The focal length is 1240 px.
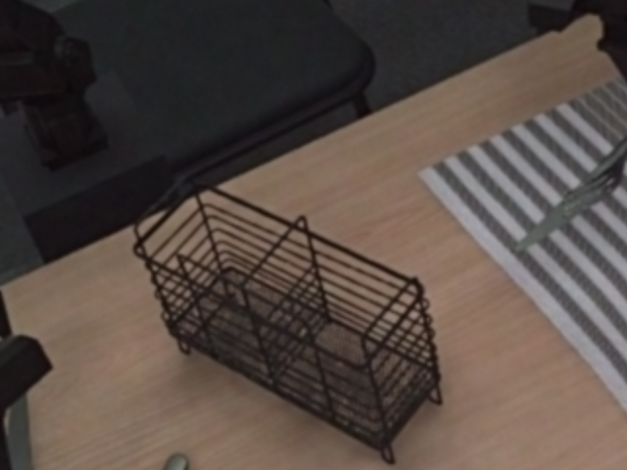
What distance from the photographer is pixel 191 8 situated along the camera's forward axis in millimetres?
1545

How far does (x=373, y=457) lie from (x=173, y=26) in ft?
2.613

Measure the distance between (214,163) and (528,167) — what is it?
0.461 m

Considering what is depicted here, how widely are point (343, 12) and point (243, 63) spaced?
2.628ft

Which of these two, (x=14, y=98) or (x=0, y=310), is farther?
(x=14, y=98)

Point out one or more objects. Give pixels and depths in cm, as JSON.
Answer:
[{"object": "silver fork", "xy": [618, 177], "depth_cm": 83.7}, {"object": "black wire cutlery holder", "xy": [412, 406], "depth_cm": 88.4}]

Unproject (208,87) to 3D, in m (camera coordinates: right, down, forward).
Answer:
(-0.120, -0.169, 1.435)

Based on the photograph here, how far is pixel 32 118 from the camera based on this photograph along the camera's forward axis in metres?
1.112

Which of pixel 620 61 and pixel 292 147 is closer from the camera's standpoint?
pixel 620 61

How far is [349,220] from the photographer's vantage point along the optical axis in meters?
1.038

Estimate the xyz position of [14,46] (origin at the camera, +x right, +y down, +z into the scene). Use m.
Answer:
(-0.242, -0.153, 1.017)

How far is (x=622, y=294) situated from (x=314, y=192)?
27.9 centimetres

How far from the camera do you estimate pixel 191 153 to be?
1387 mm

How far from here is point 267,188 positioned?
3.539 ft

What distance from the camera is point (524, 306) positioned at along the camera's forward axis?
0.949m

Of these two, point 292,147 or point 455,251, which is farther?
point 292,147

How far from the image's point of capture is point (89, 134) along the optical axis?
1144 millimetres

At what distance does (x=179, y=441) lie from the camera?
91.5 centimetres
